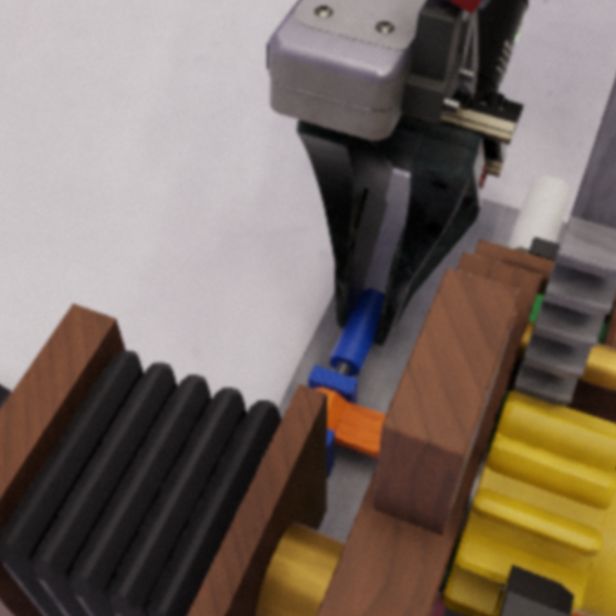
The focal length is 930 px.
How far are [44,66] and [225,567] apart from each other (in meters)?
0.44

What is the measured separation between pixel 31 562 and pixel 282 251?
27.7cm

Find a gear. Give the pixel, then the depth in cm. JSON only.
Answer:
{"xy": [560, 465], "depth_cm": 15.0}

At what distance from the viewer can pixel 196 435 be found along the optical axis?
0.24 metres

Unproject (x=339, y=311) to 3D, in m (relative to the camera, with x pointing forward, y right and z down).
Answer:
(0.410, 0.014, 0.002)

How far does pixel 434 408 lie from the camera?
0.429ft

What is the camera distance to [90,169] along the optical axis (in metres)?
0.52

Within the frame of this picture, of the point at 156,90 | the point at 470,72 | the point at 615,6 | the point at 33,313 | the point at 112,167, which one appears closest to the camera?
the point at 470,72

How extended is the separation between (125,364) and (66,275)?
0.24 m

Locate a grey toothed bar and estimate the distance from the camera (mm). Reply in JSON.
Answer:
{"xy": [560, 355], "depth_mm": 156}

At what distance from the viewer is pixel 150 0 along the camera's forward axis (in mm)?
605

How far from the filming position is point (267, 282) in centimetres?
47.1

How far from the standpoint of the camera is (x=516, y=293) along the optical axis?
0.14 meters

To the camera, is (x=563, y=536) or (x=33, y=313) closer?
(x=563, y=536)

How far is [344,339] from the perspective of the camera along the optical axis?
1.345ft

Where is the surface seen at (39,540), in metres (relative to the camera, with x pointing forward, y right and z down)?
(0.226, -0.065, 0.056)

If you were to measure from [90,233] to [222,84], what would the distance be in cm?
13.2

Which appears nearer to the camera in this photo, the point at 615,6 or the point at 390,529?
the point at 390,529

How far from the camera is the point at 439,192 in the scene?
34.0 centimetres
